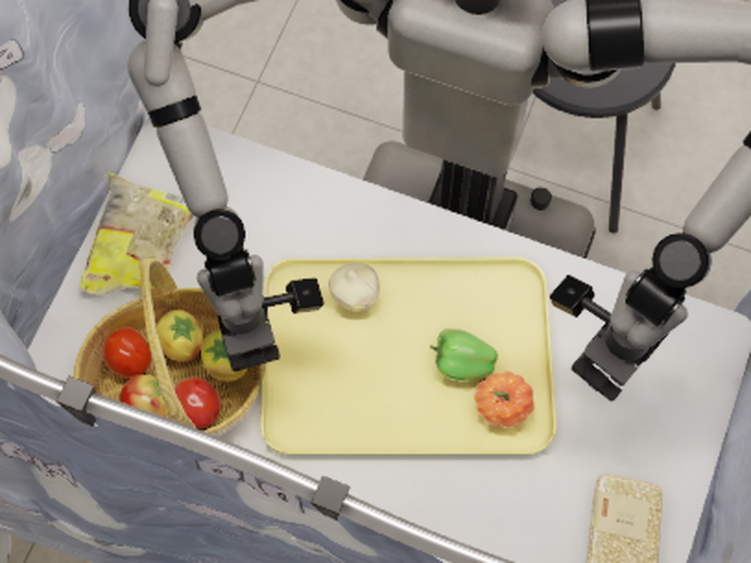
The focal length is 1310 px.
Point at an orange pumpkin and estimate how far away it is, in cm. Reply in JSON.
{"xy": [495, 392], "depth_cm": 184.6}
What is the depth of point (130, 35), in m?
1.98
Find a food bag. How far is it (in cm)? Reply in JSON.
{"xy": [133, 226], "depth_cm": 199.0}
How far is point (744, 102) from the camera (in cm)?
292.5
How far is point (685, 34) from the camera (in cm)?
148.6
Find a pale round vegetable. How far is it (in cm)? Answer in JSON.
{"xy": [345, 287], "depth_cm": 192.3}
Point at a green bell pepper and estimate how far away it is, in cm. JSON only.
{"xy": [458, 357], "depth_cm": 188.6}
